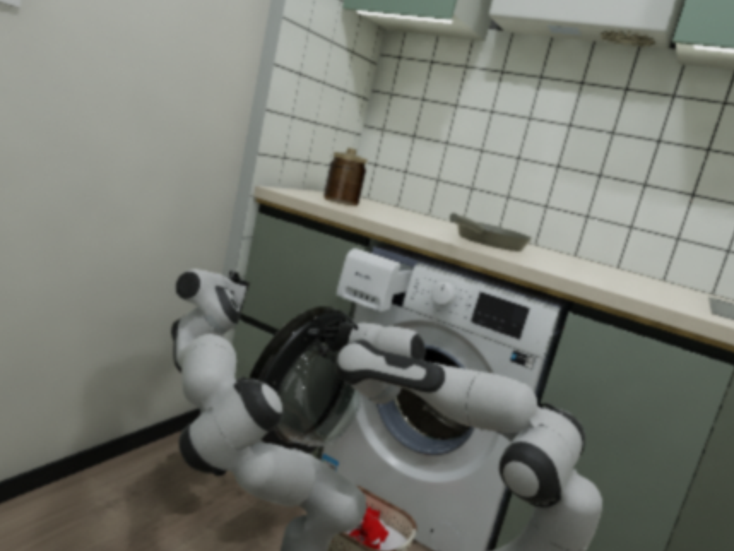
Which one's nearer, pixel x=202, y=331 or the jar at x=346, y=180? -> pixel x=202, y=331
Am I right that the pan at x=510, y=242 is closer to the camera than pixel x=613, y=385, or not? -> No.
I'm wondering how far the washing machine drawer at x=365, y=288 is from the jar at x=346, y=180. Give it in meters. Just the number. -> 0.52
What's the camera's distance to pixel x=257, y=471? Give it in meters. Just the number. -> 1.11
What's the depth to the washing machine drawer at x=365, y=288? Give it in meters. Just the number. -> 1.65
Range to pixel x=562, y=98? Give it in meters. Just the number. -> 2.06
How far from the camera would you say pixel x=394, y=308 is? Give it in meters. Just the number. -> 1.76
